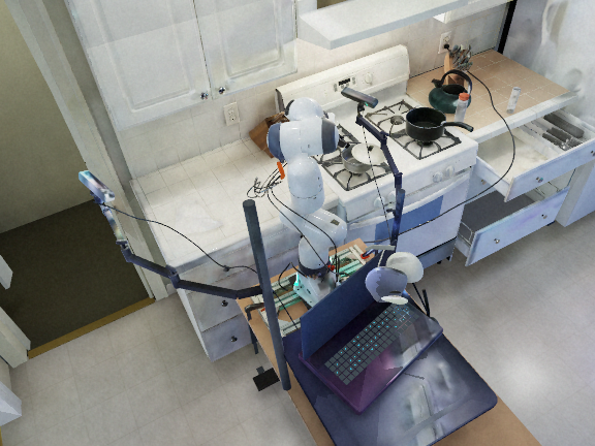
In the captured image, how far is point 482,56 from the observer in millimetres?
2934

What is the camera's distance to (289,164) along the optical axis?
1466 mm

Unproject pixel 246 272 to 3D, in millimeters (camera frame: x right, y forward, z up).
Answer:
(-230, 2172, -220)

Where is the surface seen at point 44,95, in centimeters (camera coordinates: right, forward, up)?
(-155.2, 294.4, 78.3)

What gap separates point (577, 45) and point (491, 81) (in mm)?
431

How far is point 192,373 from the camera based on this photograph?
8.497 ft

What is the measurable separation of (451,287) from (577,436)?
0.943m

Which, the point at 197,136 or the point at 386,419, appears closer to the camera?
the point at 386,419

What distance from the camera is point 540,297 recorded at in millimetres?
2822

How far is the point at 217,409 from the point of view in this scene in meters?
2.450

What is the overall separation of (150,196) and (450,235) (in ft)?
5.377

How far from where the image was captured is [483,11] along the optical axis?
276.2 cm

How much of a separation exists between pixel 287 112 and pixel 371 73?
80.7 centimetres

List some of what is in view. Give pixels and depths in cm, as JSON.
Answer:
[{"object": "dark navy slab", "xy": [439, 377], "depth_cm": 146.5}, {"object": "dark green kettle", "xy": [448, 101], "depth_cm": 247.3}, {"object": "open white drawer", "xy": [537, 173], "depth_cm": 233.3}, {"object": "counter drawer", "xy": [236, 332], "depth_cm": 244.2}, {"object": "black saucepan", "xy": [428, 120], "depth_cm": 244.9}, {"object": "laptop", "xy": [359, 326], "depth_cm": 155.9}]

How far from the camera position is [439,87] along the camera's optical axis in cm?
255.6

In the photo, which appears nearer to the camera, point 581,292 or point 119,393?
point 119,393

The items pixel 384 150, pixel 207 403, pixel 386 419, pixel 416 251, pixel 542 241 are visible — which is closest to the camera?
pixel 386 419

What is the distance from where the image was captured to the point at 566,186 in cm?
293.8
